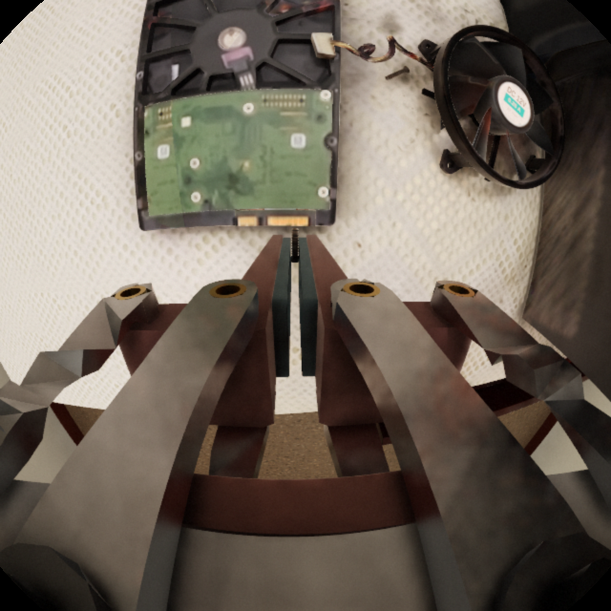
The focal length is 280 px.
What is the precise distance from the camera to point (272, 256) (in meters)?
0.078

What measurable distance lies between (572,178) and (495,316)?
0.174 meters

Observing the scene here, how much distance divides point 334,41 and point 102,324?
133mm

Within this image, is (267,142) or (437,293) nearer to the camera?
(437,293)

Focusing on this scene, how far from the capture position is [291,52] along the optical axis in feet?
0.298

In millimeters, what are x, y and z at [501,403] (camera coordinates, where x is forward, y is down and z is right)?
(281, 127, 254)

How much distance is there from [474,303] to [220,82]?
0.136 meters

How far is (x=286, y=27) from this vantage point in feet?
0.274

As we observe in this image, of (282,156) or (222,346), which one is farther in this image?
(282,156)

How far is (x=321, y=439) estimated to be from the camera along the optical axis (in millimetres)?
1412

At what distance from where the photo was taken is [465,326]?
3.7 cm

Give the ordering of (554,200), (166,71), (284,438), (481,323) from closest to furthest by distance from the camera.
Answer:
1. (481,323)
2. (166,71)
3. (554,200)
4. (284,438)

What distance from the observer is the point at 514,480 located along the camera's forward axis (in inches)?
0.50

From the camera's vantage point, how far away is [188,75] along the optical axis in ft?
0.293

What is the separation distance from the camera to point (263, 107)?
0.323 feet

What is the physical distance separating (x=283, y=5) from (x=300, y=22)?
0.048 feet

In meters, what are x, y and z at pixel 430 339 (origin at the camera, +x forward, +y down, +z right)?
(0.030, 0.004, 0.015)

